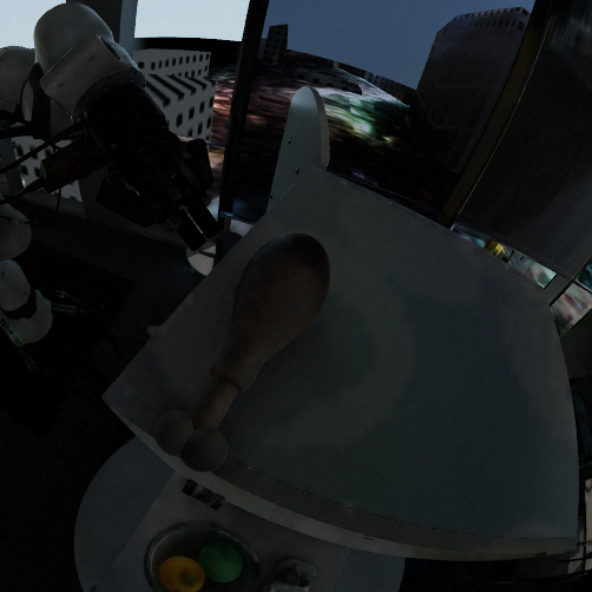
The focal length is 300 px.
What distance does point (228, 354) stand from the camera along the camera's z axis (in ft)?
0.34

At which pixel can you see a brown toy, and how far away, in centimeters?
(303, 274), 11.5 centimeters

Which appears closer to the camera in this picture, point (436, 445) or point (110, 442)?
point (436, 445)

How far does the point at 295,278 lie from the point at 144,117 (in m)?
0.22

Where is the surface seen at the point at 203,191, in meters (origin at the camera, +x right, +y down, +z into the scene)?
(-0.090, -0.102, 0.269)

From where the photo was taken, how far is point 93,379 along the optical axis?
0.87 m

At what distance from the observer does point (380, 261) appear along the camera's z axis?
0.19 meters

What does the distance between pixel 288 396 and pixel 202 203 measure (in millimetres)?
210

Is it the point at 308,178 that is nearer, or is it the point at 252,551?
the point at 308,178

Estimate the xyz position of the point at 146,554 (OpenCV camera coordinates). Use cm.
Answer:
(-20.2, 37.9, 27.5)

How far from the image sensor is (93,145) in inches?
9.70

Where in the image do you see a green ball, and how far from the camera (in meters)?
(211, 558), 0.298 meters

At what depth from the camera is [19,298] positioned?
522 millimetres

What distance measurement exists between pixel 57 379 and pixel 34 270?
1.540 feet

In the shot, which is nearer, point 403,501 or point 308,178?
point 403,501

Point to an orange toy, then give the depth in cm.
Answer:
(170, 571), 26.3 cm

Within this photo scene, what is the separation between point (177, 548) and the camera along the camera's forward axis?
0.33 meters

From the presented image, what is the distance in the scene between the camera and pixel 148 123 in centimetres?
21.6

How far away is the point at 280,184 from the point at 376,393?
1.329 feet

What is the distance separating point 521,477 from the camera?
0.11m
